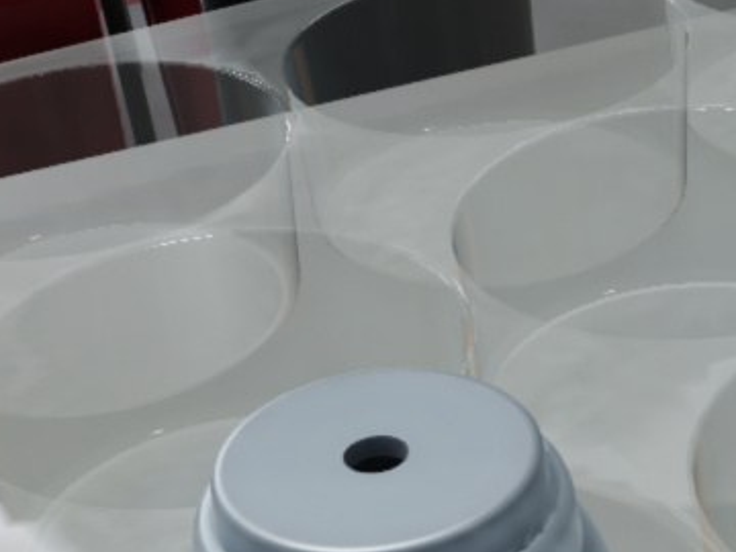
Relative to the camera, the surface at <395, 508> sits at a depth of 12in.
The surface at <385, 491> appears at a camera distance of 13in.
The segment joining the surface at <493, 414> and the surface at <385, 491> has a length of 1in.
